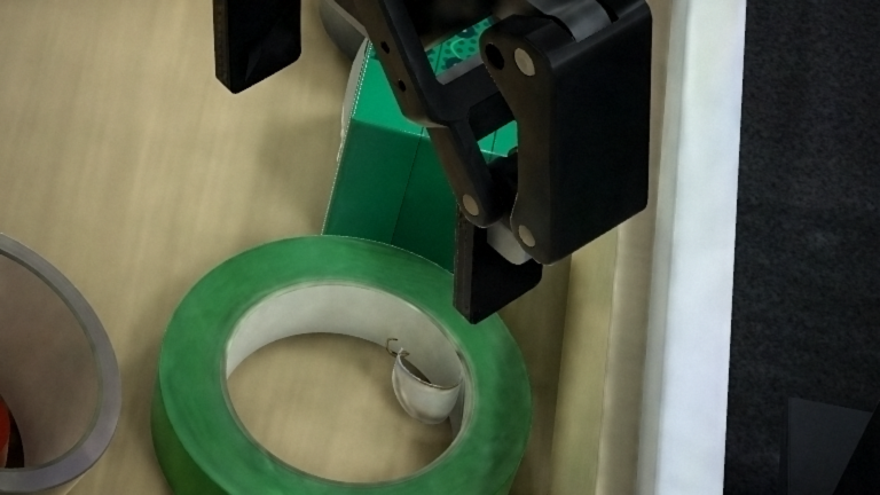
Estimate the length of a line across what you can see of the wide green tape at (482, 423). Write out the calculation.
Actual span ≈ 11.7 cm
Opposite edges: (158, 364), (525, 364)
Span in the image = 525 - 158 = 367 px
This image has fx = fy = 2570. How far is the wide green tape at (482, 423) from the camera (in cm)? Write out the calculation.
Distance from the camera = focal length × actual span / span in the image = 2570 × 11.7 / 367 = 81.9 cm
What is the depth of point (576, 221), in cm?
52.8
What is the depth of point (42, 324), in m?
0.774
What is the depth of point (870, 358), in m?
1.843
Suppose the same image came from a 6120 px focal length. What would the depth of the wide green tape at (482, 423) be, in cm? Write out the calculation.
Distance from the camera = focal length × actual span / span in the image = 6120 × 11.7 / 367 = 195.1 cm
